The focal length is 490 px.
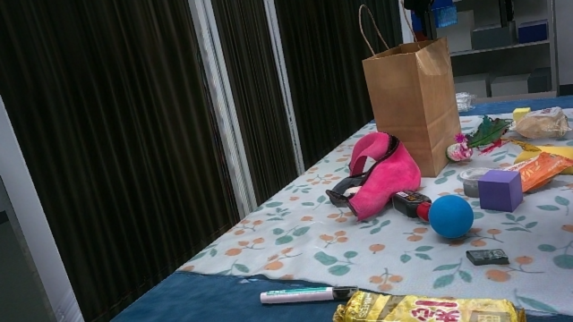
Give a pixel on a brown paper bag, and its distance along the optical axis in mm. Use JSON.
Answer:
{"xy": [414, 114], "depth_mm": 970}

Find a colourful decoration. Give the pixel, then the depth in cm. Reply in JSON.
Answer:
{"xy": [483, 140], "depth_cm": 96.6}

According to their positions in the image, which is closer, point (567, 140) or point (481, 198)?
point (481, 198)

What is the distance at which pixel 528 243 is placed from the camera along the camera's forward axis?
67.9cm

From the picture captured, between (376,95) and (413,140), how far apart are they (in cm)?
11.8

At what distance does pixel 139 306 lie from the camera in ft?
2.435

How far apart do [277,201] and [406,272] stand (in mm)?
414

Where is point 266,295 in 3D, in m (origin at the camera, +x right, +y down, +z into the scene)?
(-0.027, 0.183, 0.669)

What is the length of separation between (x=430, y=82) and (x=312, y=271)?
0.463 meters

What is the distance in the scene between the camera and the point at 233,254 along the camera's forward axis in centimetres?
84.5

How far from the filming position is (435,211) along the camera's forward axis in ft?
2.380

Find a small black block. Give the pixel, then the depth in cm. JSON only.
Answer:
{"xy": [475, 257], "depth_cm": 65.6}

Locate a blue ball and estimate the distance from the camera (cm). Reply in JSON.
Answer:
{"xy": [453, 216], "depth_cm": 70.9}

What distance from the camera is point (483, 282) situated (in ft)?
2.025

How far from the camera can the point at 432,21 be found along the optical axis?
66.1 centimetres

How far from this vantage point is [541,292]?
0.576 meters

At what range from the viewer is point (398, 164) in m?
0.931

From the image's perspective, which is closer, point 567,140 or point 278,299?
point 278,299

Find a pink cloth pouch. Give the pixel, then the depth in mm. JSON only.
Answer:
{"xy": [394, 166], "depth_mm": 924}

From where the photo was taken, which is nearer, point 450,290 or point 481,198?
point 450,290

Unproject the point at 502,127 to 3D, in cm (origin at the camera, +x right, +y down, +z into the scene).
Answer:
(40.1, -6.2, 91.5)

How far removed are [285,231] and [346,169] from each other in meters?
0.320
